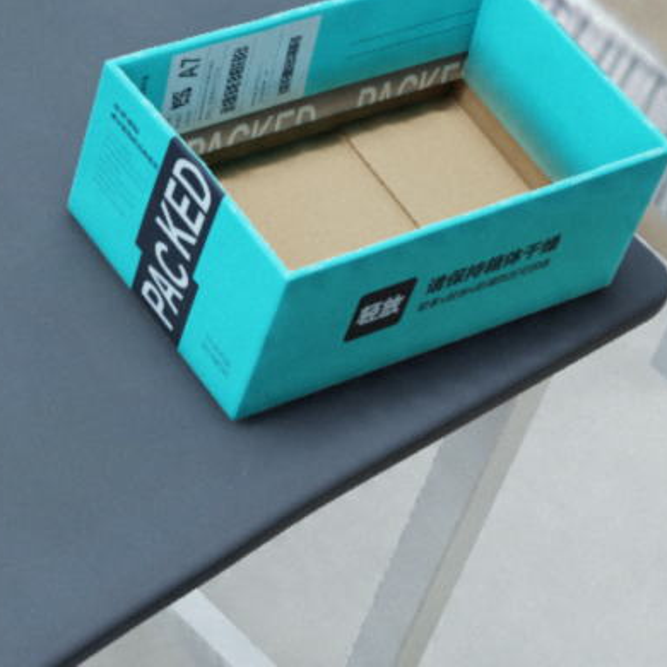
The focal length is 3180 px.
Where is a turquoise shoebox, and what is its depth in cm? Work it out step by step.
Location: (409, 223)
Opposite edges: (109, 263), (613, 80)
Apparent span = √((613 - 109)² + (263 - 80)²) = 536 px
True span ≈ 38.9 cm
Distance from the camera = focal length · true span / apparent span = 3180 · 38.9 / 536 = 230.8 cm
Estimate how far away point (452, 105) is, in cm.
246.0
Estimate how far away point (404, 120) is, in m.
2.429
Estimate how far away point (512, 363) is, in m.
2.292
